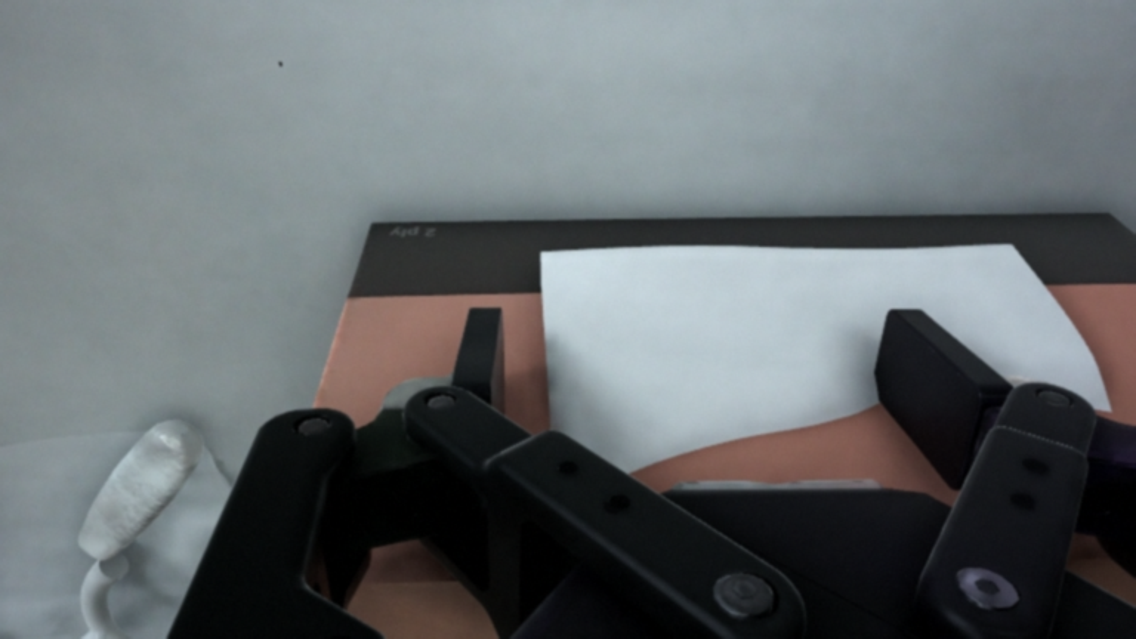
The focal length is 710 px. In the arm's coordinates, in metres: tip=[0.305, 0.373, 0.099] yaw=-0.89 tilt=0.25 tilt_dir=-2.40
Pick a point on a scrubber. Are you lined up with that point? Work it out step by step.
Scrubber: pixel (163, 475)
Going straight down, the gripper lands at: (666, 273)
Offset right in the picture ≈ -0.176 m
Offset up in the picture ≈ -0.107 m
Picture right, in the arm's axes = (cos(yaw), sin(yaw)) = (cos(-0.89), sin(-0.89)) = (0.629, -0.777)
Picture up, in the arm's axes = (-sin(yaw), cos(yaw)) = (0.777, 0.629)
Move = offset right × picture right + offset up × picture up = -0.176 × (0.629, -0.777) + (-0.107) × (0.777, 0.629) = (-0.194, 0.069) m
Target = tip + move = (0.305, 0.373) + (-0.194, 0.069) = (0.111, 0.442) m
Length of the move = √((-0.194)² + 0.069²) = 0.206 m
Lined up (within 0.02 m)? 0.206 ≥ 0.02, so no
